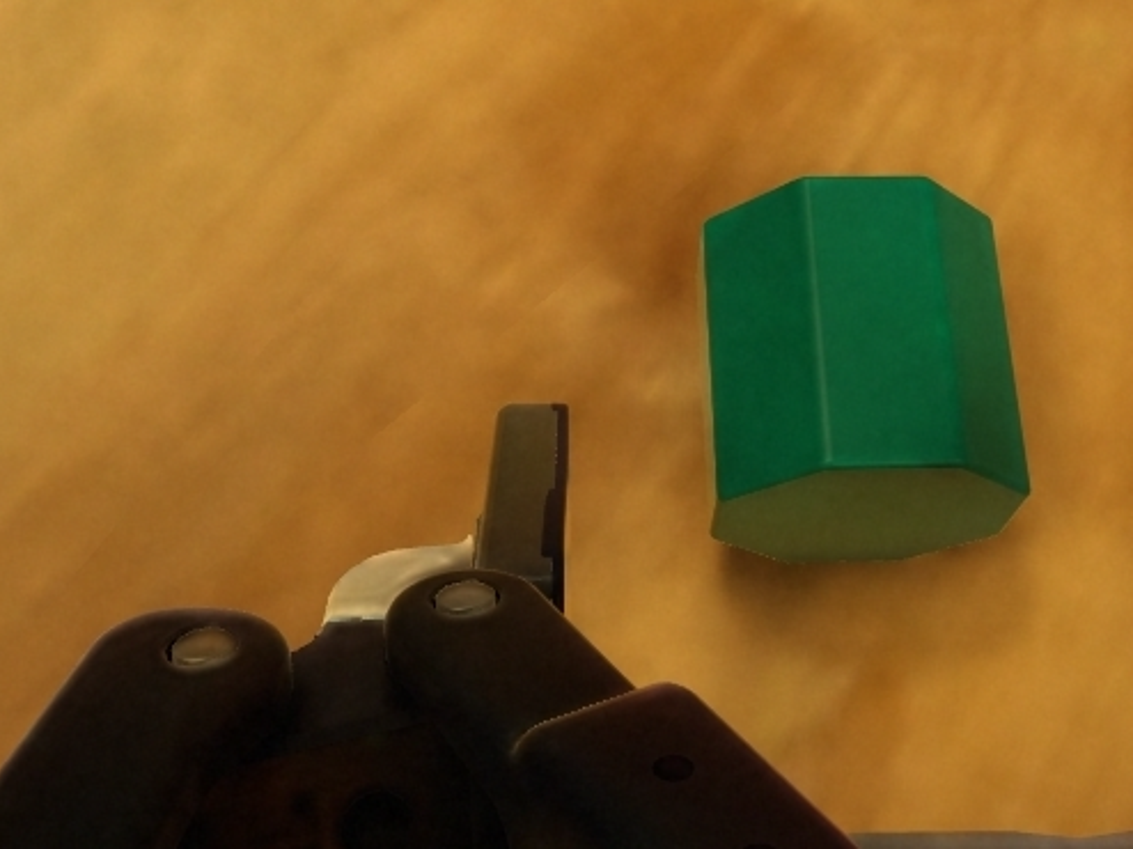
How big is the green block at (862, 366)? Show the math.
Physical size ~ 5.0 cm
Endpoints: (853, 176), (872, 561)
Size in pixels = sqrt((872 - 853)**2 + (561 - 176)**2) = 385 px
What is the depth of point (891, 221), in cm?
19.0
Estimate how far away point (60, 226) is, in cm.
22.8
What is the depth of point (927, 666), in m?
0.204
